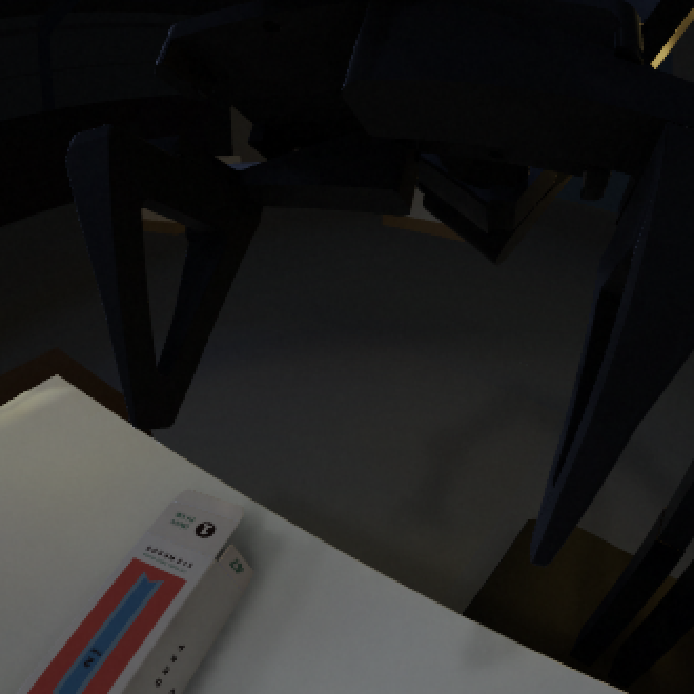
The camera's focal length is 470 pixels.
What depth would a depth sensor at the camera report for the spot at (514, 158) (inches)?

The spot at (514, 158) sits about 4.7 inches away.

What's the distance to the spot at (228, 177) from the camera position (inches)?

5.2 inches, roughly.

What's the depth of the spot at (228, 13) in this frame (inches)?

I'd estimate 3.3 inches.

